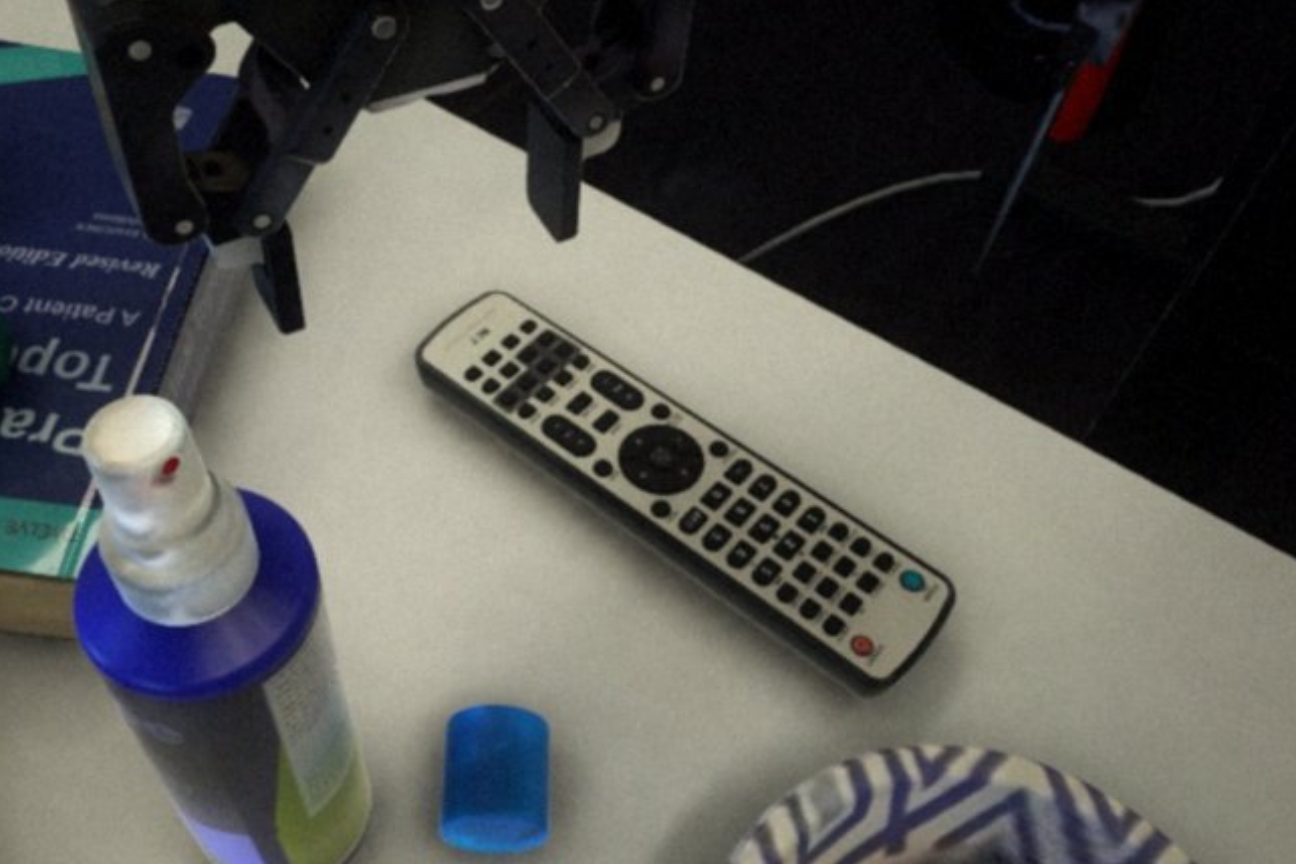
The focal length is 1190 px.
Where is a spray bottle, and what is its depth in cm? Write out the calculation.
Position in the image: (287, 750)
Edge pixels: (136, 740), (340, 664)
Size in the image = √((340 - 136)² + (740 - 664)²) = 218 px
Actual size ≈ 4.7 cm
Depth = focal length × actual size / size in the image = 1190 × 4.7 / 218 = 25.7 cm
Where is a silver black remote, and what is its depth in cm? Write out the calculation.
Position in the image: (877, 601)
Edge pixels: (449, 314), (924, 652)
Size in the image = √((924 - 449)² + (652 - 314)²) = 583 px
Actual size ≈ 20.5 cm
Depth = focal length × actual size / size in the image = 1190 × 20.5 / 583 = 41.8 cm
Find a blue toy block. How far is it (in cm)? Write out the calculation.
Position in the image: (494, 786)
Edge pixels: (494, 705), (494, 851)
Size in the image = 851 - 705 = 146 px
Actual size ≈ 4.2 cm
Depth = focal length × actual size / size in the image = 1190 × 4.2 / 146 = 34.2 cm
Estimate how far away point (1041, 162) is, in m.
1.587
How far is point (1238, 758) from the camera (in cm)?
37.5
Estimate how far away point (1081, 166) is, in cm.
171.8
